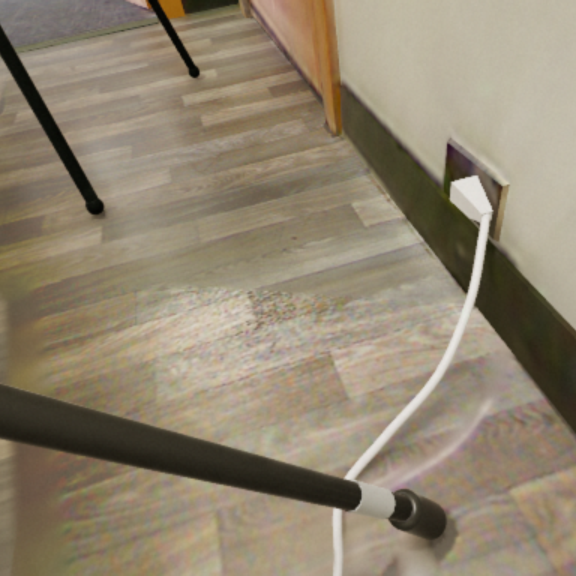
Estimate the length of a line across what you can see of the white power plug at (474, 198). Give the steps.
True span: about 3.2 cm
Opposite edges: (456, 206), (485, 194)
Apparent span = sqrt((485 - 456)^2 + (206 - 194)^2) = 31 px
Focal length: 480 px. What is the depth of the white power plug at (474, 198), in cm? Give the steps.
Distance = focal length * true span / apparent span = 480 * 3.2 / 31 = 49.5 cm
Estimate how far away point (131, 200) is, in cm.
83.2
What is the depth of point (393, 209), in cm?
73.0
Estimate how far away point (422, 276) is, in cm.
61.9
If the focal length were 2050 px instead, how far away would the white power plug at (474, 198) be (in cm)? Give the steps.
Distance = focal length * true span / apparent span = 2050 * 3.2 / 31 = 211.6 cm
